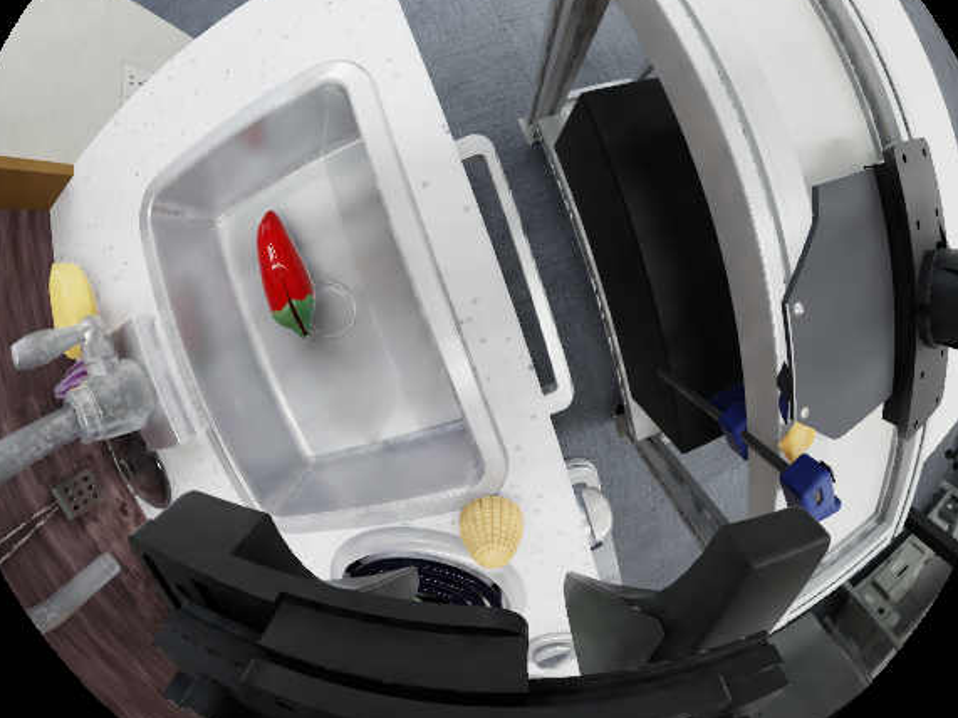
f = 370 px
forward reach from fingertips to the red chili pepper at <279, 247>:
0.099 m
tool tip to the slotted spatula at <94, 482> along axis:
0.011 m
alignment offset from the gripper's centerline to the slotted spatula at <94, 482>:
0.315 m left; 0.032 m down
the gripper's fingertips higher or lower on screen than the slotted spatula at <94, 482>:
lower
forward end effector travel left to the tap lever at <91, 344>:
0.011 m
